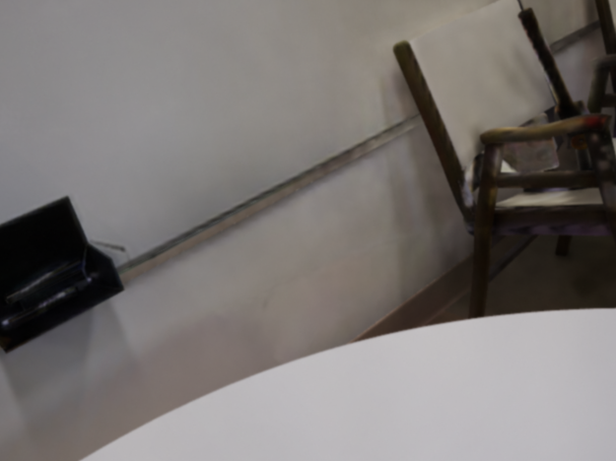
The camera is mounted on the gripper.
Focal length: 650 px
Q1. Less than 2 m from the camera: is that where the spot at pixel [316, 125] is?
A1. Yep

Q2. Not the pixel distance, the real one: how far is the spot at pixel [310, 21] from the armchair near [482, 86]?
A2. About 0.46 m

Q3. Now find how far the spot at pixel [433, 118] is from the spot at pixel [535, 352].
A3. About 1.01 m

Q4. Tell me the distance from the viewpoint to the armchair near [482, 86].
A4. About 1.54 m

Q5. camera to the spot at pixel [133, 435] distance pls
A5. About 0.49 m

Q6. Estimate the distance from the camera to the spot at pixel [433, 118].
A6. About 1.41 m

